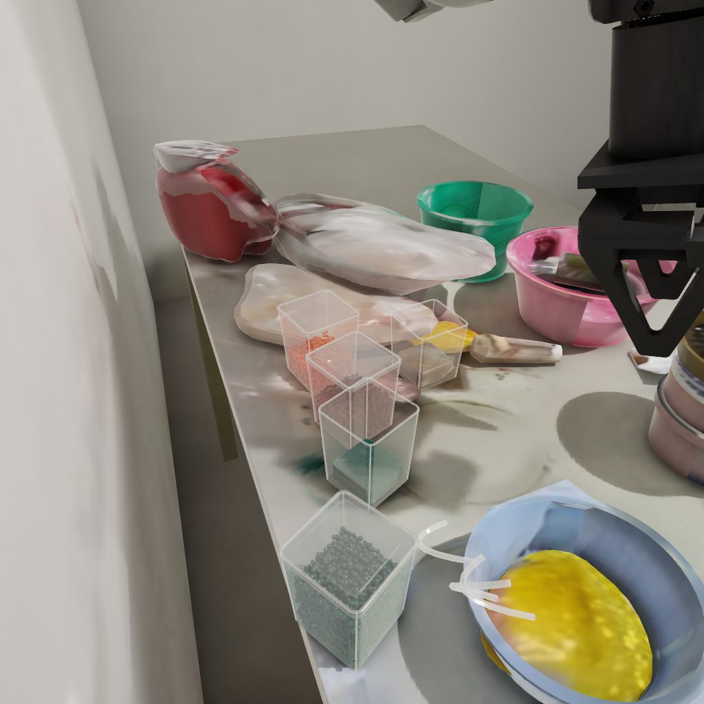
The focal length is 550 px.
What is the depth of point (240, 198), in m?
0.579
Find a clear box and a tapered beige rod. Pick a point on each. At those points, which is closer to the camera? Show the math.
Clear box: at (372, 449), depth ≈ 32.3 cm
Tapered beige rod: at (509, 346), depth ≈ 48.0 cm
Comparison: 32.3 < 48.0
Answer: clear box
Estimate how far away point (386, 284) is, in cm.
52.6
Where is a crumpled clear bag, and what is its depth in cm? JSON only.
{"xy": [363, 231], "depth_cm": 57.2}
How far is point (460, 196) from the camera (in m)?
0.662
